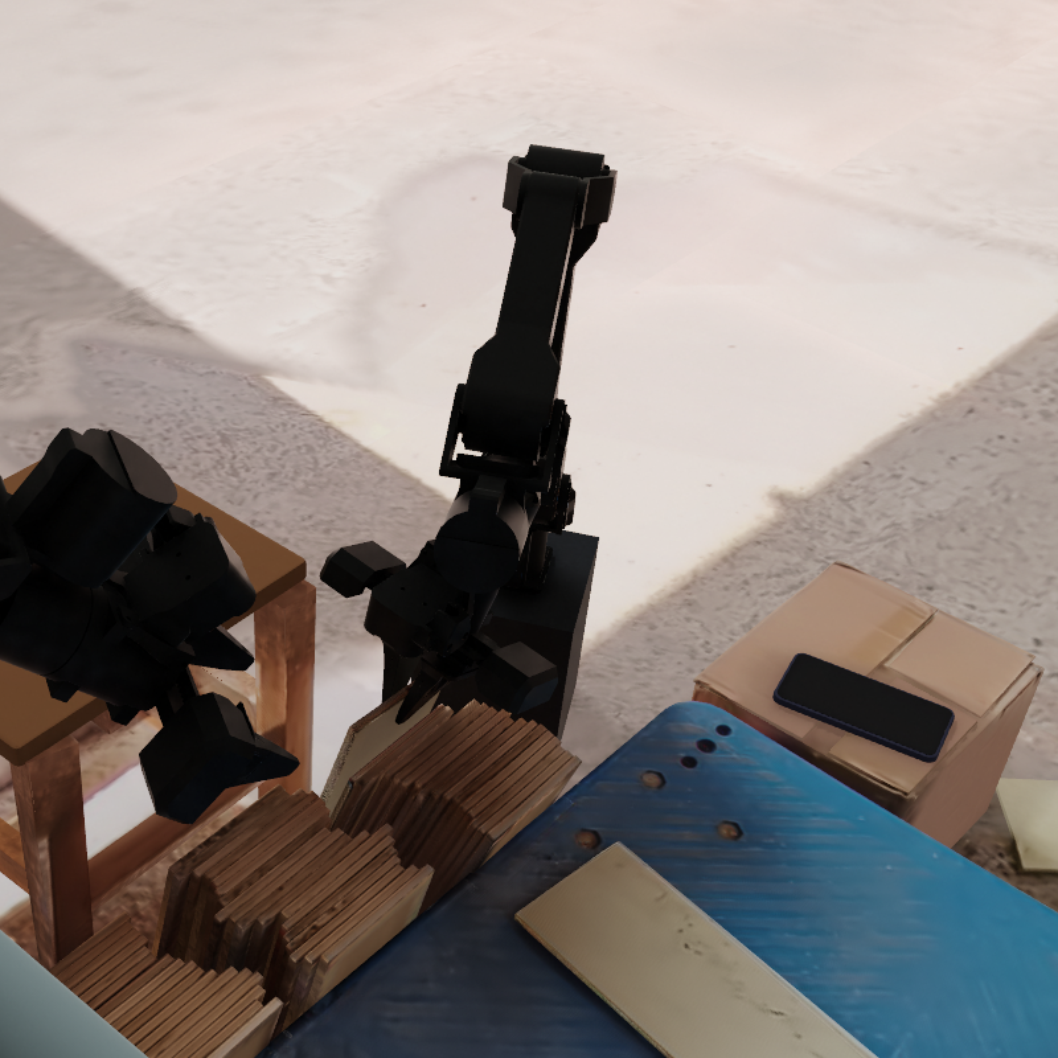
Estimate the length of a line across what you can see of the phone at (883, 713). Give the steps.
Actual span ≈ 13.9 cm
Endpoints: (783, 674), (945, 738)
Span in pixels = √((945 - 783)² + (738 - 674)²) = 174 px
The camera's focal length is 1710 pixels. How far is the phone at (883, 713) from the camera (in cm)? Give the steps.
Depth = focal length × actual span / span in pixels = 1710 × 13.9 / 174 = 136.6 cm
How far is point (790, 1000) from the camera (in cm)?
118.6
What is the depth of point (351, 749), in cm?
125.8
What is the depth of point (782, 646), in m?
1.494
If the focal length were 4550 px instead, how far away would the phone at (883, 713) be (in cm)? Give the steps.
Depth = focal length × actual span / span in pixels = 4550 × 13.9 / 174 = 363.5 cm
